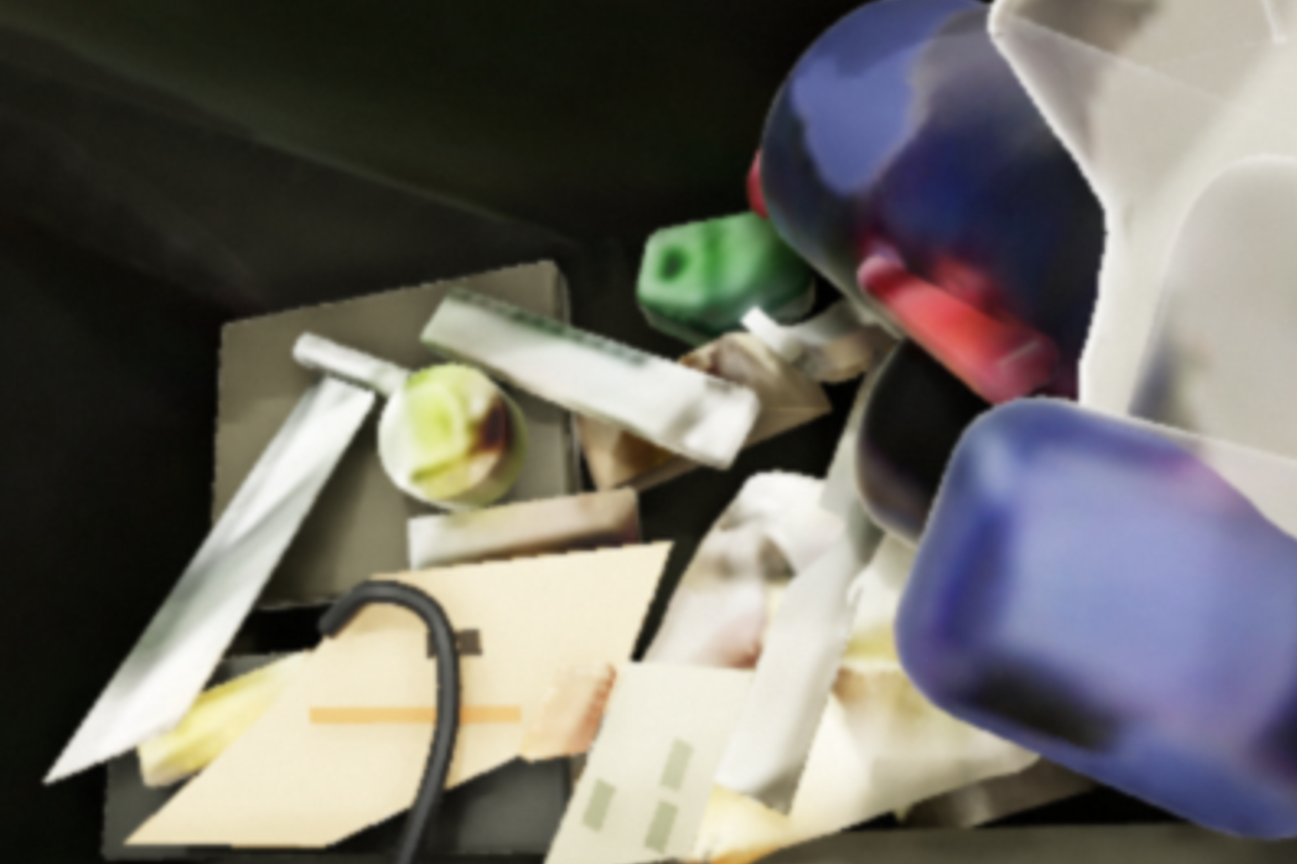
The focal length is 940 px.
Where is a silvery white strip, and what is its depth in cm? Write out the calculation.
Pixel: (206, 630)
Opposite edges: (110, 756), (357, 388)
Size in the image = √((357 − 110)² + (756 − 388)²) = 443 px
Actual size ≈ 9.3 cm
Distance from the camera = focal length × actual size / size in the image = 940 × 9.3 / 443 = 19.7 cm
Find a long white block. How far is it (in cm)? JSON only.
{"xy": [555, 357], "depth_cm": 20.6}
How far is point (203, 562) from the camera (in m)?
0.209
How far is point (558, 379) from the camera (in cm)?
20.3
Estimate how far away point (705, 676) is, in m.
0.162
